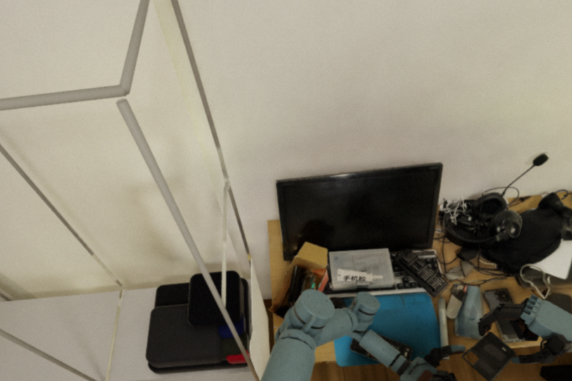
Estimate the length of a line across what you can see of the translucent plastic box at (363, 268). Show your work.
Actual span: about 18.3 cm
Edges: (330, 271), (392, 267)
Span in pixels = sqrt((392 - 330)^2 + (271 - 267)^2) = 62 px
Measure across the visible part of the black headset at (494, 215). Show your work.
Actual span: about 15.3 cm
Edges: (487, 194), (503, 240)
Span in pixels = sqrt((503 - 487)^2 + (240 - 194)^2) = 49 px
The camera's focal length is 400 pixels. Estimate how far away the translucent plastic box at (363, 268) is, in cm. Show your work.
Depth = focal length * actual span / span in pixels = 400 * 18.3 / 62 = 118.1 cm
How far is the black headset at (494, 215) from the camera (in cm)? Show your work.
Depth = focal length * actual span / span in pixels = 400 * 15.3 / 49 = 124.9 cm
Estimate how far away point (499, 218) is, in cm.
120.1
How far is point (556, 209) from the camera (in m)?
1.256
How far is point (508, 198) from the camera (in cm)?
137.3
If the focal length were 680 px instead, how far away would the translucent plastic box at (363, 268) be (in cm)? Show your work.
Depth = focal length * actual span / span in pixels = 680 * 18.3 / 62 = 200.7 cm
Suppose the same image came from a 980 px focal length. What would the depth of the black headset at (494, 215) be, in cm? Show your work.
Depth = focal length * actual span / span in pixels = 980 * 15.3 / 49 = 306.0 cm
